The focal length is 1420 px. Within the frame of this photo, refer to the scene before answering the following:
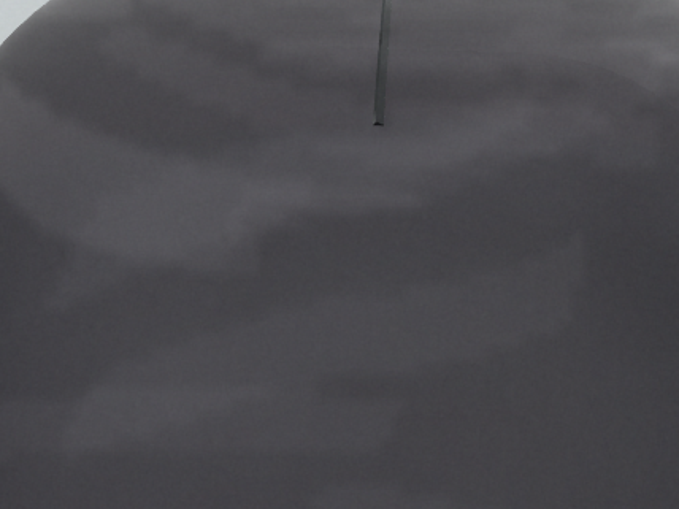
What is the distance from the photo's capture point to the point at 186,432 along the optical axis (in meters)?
0.06

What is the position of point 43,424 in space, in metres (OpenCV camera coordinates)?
(-0.014, 0.008, 0.065)

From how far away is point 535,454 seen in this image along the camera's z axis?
6.2 cm

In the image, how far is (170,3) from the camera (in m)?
0.10

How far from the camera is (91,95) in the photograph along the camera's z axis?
0.09 metres

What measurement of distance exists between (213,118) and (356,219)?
13 millimetres

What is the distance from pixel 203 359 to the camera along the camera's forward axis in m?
0.07

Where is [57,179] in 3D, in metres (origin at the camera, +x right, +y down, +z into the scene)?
(-0.016, -0.004, 0.079)

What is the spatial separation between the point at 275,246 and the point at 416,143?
12mm

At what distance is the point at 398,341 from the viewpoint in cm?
6.6

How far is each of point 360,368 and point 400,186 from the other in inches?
0.53

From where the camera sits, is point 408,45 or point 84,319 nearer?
point 84,319

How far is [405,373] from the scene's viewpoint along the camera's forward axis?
0.213ft

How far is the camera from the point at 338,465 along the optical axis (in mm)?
62

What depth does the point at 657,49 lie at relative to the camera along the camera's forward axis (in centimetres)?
9.4

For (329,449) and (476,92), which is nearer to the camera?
(329,449)

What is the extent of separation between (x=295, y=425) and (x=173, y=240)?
0.55 inches

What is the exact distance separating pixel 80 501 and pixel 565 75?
0.04 m

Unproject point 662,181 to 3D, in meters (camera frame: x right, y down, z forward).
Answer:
(0.018, -0.004, 0.079)
